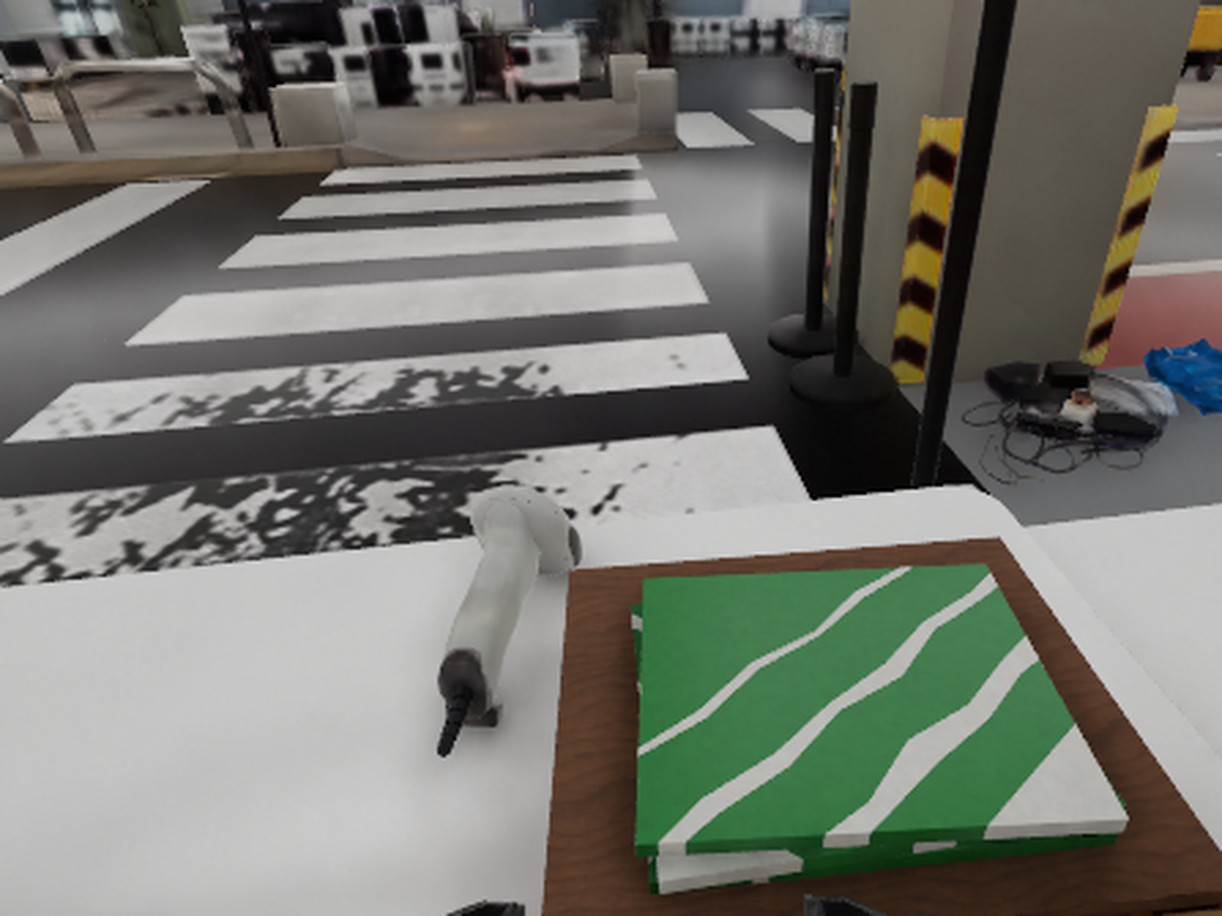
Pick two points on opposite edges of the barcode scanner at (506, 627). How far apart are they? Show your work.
Actual size ≈ 14.4 cm
Edges: (486, 727), (535, 492)
Size in pixels = √((535 − 486)² + (727 − 492)²) = 240 px
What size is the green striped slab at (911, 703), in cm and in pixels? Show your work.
Actual size ≈ 15.0 cm
Edges: (639, 718), (1060, 696)
Size in pixels = √((1060 − 639)² + (718 − 696)²) = 422 px
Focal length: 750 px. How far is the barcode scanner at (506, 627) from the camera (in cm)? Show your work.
Distance = focal length × actual size ÷ size in pixels = 750 × 14.4 ÷ 240 = 45.0 cm
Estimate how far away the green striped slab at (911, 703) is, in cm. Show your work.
Distance = focal length × actual size ÷ size in pixels = 750 × 15.0 ÷ 422 = 26.7 cm
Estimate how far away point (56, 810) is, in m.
0.396
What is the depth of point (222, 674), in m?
0.474
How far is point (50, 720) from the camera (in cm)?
44.6
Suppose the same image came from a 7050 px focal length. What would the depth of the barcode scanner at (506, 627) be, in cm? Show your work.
Distance = focal length × actual size ÷ size in pixels = 7050 × 14.4 ÷ 240 = 423.0 cm
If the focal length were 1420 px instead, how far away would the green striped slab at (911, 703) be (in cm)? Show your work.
Distance = focal length × actual size ÷ size in pixels = 1420 × 15.0 ÷ 422 = 50.5 cm
